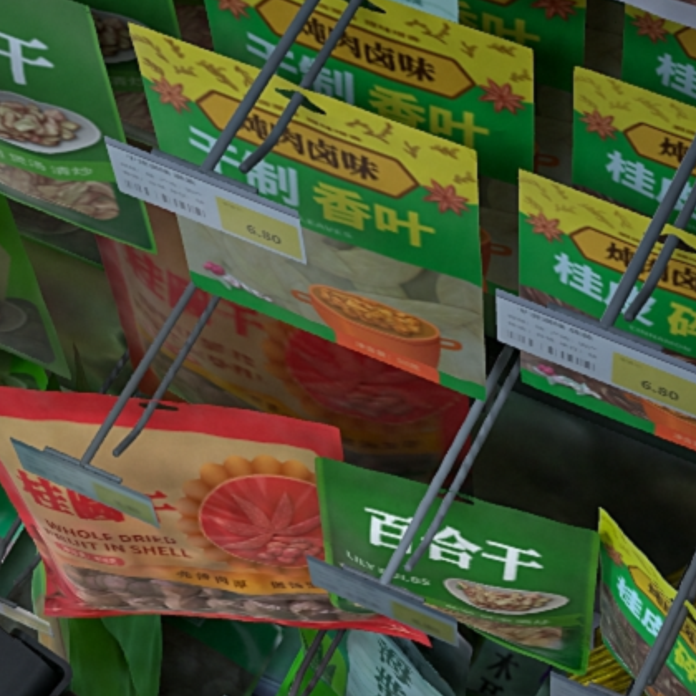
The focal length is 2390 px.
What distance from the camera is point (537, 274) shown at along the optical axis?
101.5 cm

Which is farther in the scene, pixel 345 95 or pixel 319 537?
pixel 319 537

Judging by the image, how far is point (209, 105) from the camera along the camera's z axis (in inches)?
40.22

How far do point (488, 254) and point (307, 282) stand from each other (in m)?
0.091

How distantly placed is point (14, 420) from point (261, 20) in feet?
1.253

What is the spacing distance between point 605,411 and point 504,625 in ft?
1.043

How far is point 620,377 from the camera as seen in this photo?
0.889 m

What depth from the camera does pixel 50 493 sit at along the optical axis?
4.606 feet

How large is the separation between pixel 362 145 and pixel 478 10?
112 mm

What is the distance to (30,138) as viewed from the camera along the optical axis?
3.622ft

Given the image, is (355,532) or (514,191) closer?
(514,191)

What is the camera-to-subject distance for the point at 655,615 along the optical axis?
127.6cm

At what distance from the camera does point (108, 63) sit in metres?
1.133

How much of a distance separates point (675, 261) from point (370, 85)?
0.573 feet

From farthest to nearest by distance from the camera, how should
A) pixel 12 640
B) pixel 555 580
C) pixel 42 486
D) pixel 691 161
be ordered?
pixel 12 640 > pixel 42 486 > pixel 555 580 > pixel 691 161

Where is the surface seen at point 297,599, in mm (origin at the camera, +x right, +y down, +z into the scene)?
(-32, 157, 1497)

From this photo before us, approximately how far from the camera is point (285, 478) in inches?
53.00

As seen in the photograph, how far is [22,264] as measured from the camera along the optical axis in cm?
149.3

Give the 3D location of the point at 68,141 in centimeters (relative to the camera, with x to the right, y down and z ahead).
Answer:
(-12.8, -9.5, 110.1)

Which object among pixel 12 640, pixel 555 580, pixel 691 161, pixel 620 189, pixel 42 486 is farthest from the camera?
pixel 12 640

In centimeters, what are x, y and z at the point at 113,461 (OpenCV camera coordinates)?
(-13.4, 6.5, 136.7)

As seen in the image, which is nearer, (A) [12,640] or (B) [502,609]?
(B) [502,609]

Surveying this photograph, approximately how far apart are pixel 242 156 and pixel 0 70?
0.392ft
